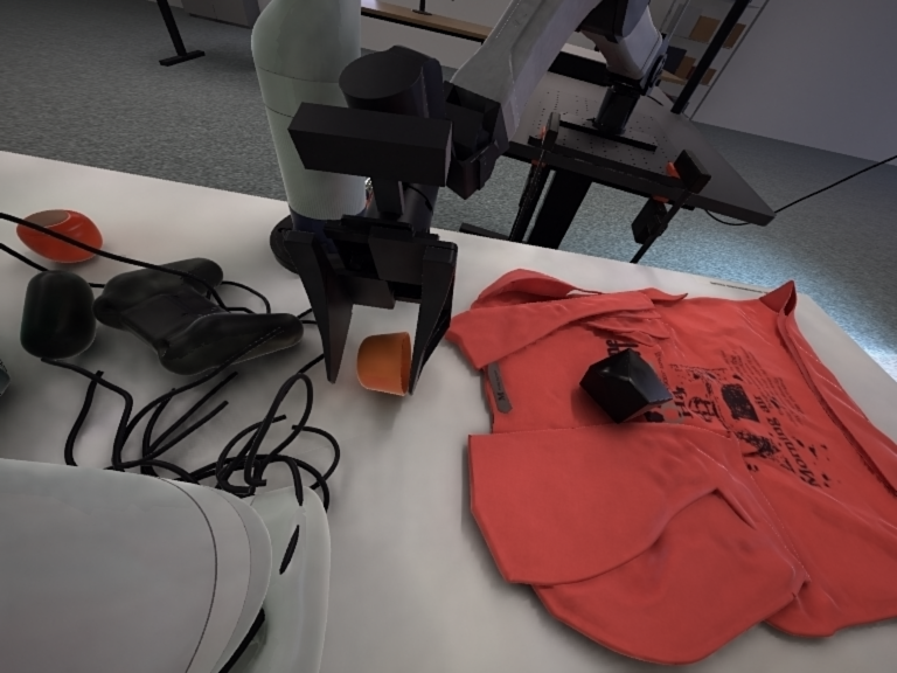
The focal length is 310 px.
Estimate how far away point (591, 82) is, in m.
1.054
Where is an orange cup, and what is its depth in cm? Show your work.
Pixel: (383, 366)
Endpoints: (383, 334), (383, 391)
Apparent size = 391 - 334 = 57 px
Physical size ≈ 5.1 cm
Distance from the camera = focal length × physical size / apparent size = 310 × 5.1 / 57 = 27.7 cm
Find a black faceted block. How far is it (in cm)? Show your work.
Pixel: (626, 370)
Endpoints: (602, 409), (649, 365)
Apparent size = √((649 - 602)² + (409 - 365)²) = 64 px
Physical size ≈ 6.3 cm
Distance from the camera = focal length × physical size / apparent size = 310 × 6.3 / 64 = 30.5 cm
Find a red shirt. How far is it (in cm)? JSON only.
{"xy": [654, 491], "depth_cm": 25.4}
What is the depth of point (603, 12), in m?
0.328
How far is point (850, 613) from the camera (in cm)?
23.3
